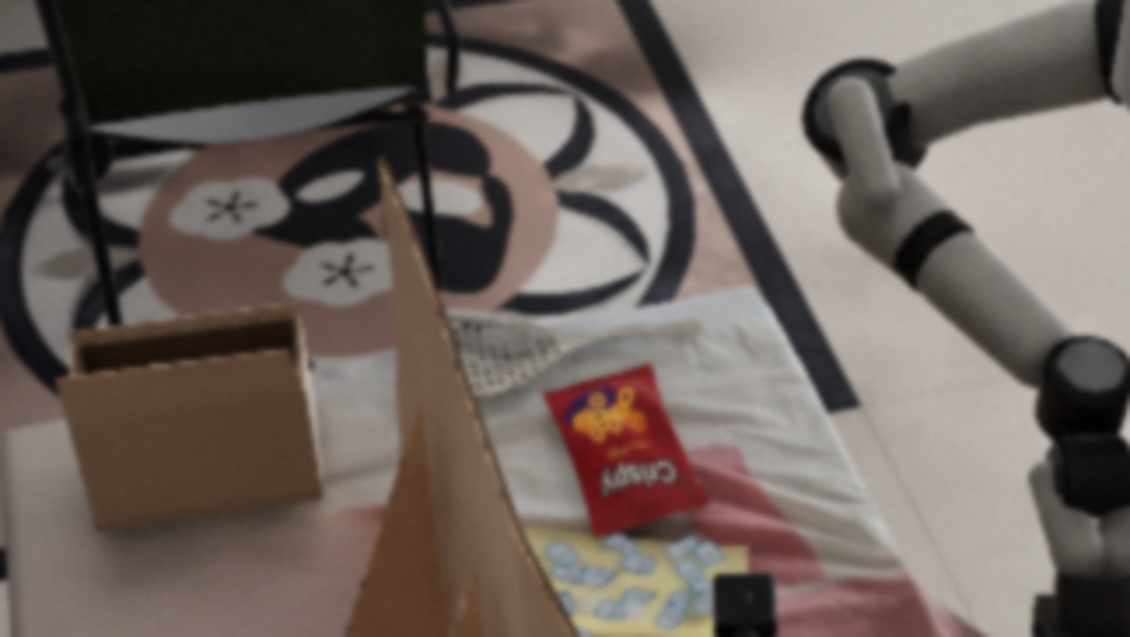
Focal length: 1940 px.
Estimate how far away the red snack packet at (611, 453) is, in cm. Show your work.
Actual size ≈ 10.2 cm
Edge pixels: (573, 467), (674, 431)
Size in the image = √((674 - 573)² + (467 - 431)²) = 107 px
Distance from the camera = focal length × actual size / size in the image = 1940 × 10.2 / 107 = 184.9 cm
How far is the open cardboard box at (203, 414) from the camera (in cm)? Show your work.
Actual size ≈ 21.1 cm
Edge pixels: (70, 433), (314, 399)
Size in the image = √((314 - 70)² + (433 - 399)²) = 246 px
Distance from the camera = focal length × actual size / size in the image = 1940 × 21.1 / 246 = 166.4 cm
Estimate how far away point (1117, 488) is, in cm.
132.4
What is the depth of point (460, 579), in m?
1.55
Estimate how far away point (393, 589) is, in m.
1.60
